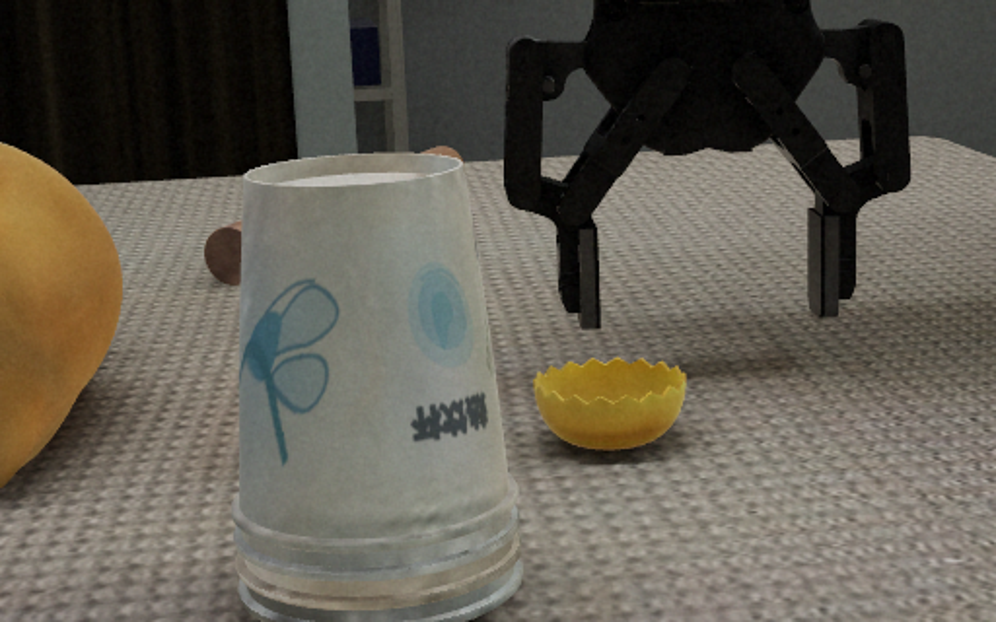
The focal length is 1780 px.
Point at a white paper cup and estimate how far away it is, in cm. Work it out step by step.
Location: (355, 422)
Edges: (239, 353), (492, 353)
Size in pixels = 492 - 239 = 253 px
True size: about 6.1 cm
Depth = focal length * true size / size in pixels = 1780 * 6.1 / 253 = 42.9 cm
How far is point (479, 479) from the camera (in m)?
0.43
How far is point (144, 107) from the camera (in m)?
1.67
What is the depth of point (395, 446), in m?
0.41
